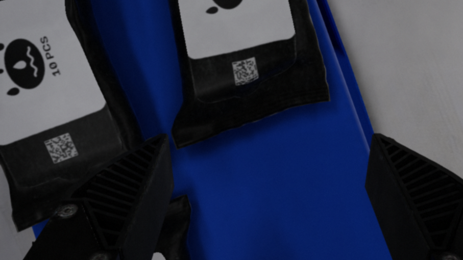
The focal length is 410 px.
The gripper is lined up with the black package seen at (259, 6) once it moves 4 millimetres left and 47 millimetres up.
Only counting the approach direction, the black package seen at (259, 6) is forward of the fingertip plane by 50 millimetres.
The lateral shift required before the jaws line up with pixel (447, 144) is 140 millimetres right.
To aim the arm at pixel (74, 145), jog it 93 millimetres left and 10 millimetres down.
In the gripper's frame, pixel (447, 144) sits relative to its pointing line, up or down, at 74 millimetres down.
To be level with pixel (447, 144), the gripper must still advance 118 millimetres.
